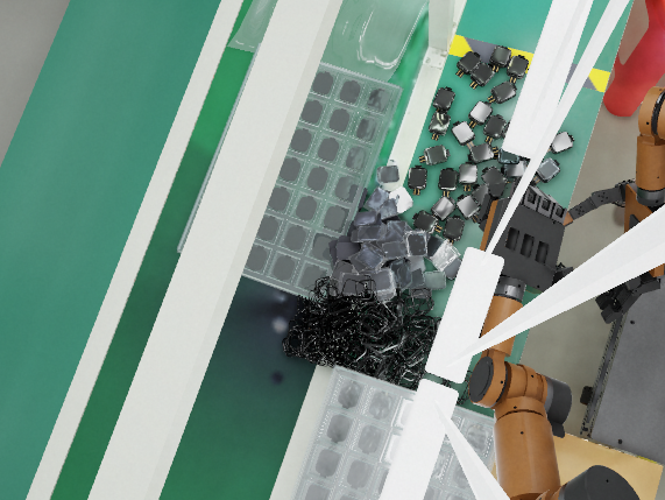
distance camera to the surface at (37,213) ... 5.2 ft.
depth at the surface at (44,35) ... 8.2 ft.
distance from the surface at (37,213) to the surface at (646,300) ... 4.3 ft.
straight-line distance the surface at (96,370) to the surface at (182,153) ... 1.5 ft.
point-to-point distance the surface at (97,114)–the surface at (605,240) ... 4.5 ft.
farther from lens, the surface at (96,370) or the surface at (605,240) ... The surface at (605,240).
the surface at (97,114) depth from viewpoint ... 5.3 ft.
